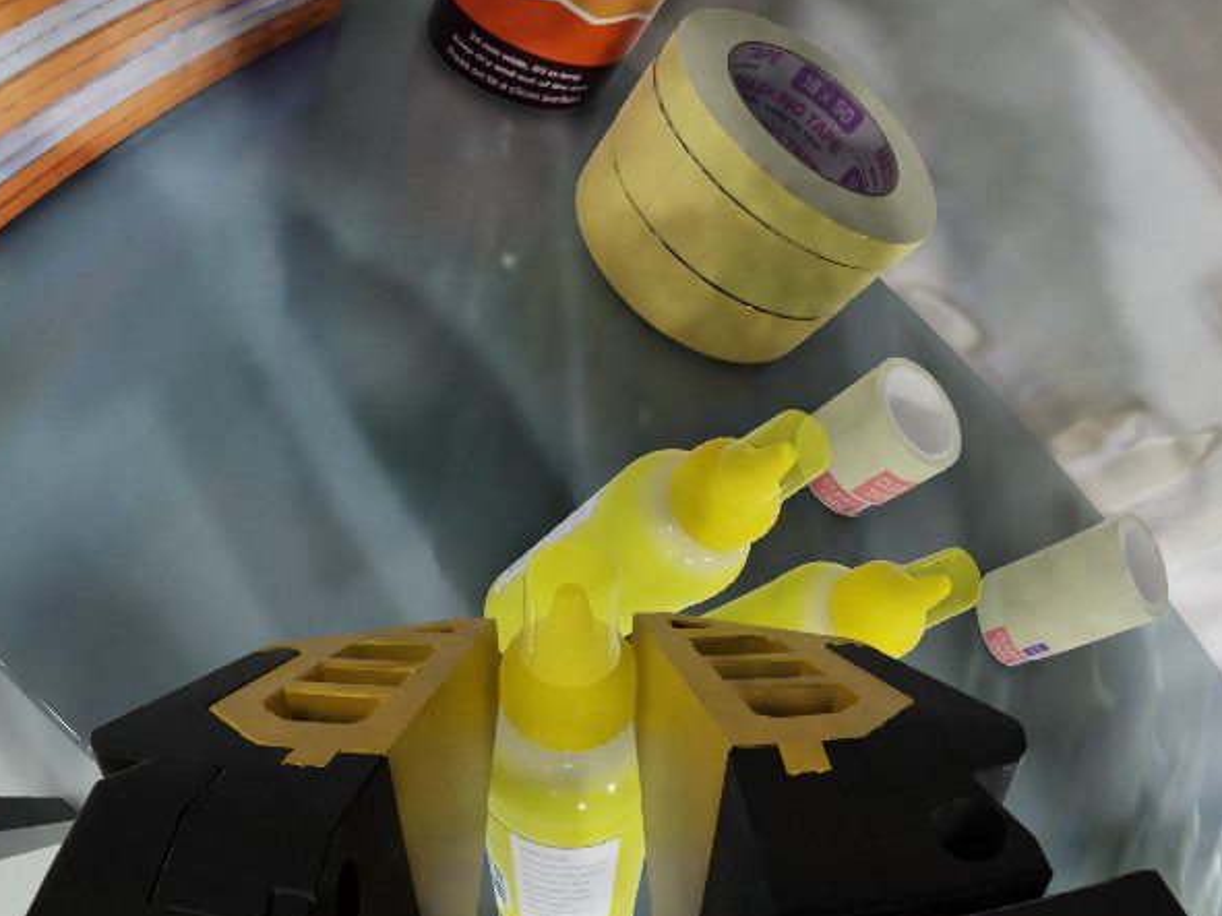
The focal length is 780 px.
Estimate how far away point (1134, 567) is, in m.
0.273
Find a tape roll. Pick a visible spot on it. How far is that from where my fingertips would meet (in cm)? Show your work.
Where the fingertips would meet: at (567, 656), depth ≈ 11.8 cm
Tape roll: at (693, 300), depth ≈ 27.7 cm
Forward = object depth - fingertip depth = 27.7 - 11.8 = 15.9 cm
Right of the fingertips ≈ 4.5 cm
Down from the fingertips ≈ -8.6 cm
Total distance = √(forward² + right² + down²) = √(15.9² + 4.5² + (-8.6)²) = 18.6 cm
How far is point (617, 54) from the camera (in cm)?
31.1
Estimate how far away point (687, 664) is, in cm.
8.1
